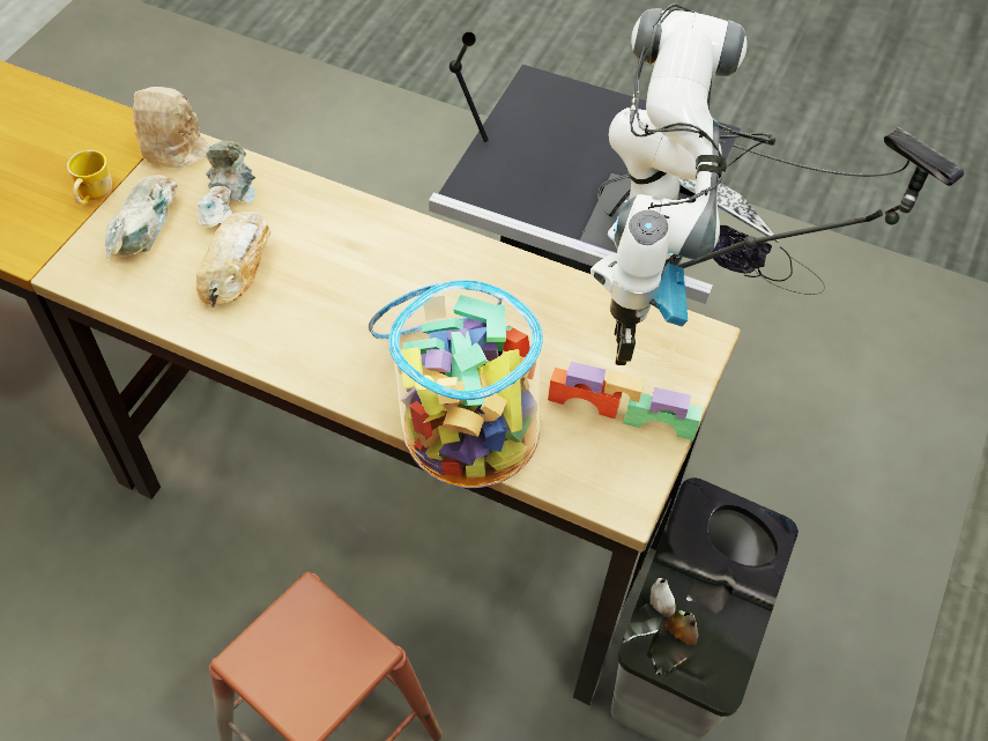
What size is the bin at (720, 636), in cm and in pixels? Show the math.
Real span ≈ 68.0 cm
Opposite edges: (656, 740), (746, 499)
Span in pixels = sqrt((746 - 656)^2 + (740 - 499)^2) = 257 px
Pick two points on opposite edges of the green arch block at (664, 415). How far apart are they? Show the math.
Real span ≈ 14.8 cm
Opposite edges: (627, 407), (699, 424)
Span in pixels = sqrt((699 - 627)^2 + (424 - 407)^2) = 74 px
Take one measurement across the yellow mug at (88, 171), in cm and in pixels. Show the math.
Real span ≈ 11.9 cm
Opposite edges: (83, 150), (95, 199)
Span in pixels = sqrt((95 - 83)^2 + (199 - 150)^2) = 50 px
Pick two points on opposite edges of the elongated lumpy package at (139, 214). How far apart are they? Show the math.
Real span ≈ 22.7 cm
Opposite edges: (118, 256), (161, 175)
Span in pixels = sqrt((161 - 118)^2 + (256 - 175)^2) = 92 px
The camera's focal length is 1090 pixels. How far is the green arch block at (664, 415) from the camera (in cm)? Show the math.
Depth = focal length * real span / span in pixels = 1090 * 14.8 / 74 = 218.0 cm
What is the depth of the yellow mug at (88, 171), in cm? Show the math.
Depth = focal length * real span / span in pixels = 1090 * 11.9 / 50 = 259.4 cm
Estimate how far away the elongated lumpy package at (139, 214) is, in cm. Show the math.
Depth = focal length * real span / span in pixels = 1090 * 22.7 / 92 = 268.9 cm
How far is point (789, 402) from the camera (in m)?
3.519
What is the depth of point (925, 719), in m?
2.943
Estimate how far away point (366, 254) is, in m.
2.557
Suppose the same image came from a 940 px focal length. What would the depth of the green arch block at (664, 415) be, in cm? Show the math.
Depth = focal length * real span / span in pixels = 940 * 14.8 / 74 = 188.0 cm
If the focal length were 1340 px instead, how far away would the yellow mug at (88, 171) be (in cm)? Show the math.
Depth = focal length * real span / span in pixels = 1340 * 11.9 / 50 = 318.9 cm
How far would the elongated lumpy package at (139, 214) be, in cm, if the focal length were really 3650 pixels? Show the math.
Depth = focal length * real span / span in pixels = 3650 * 22.7 / 92 = 900.6 cm
